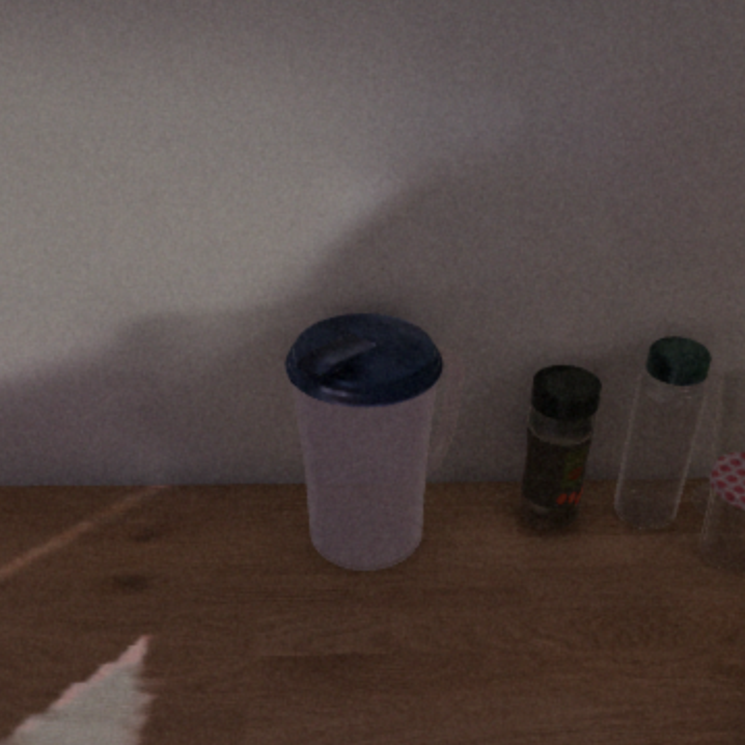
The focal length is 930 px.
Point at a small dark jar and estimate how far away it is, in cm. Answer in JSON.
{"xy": [540, 490], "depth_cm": 93.2}
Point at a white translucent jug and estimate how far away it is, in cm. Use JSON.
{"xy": [357, 497], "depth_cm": 84.6}
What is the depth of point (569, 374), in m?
0.90
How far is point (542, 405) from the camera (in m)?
0.88
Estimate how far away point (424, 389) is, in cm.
79.1
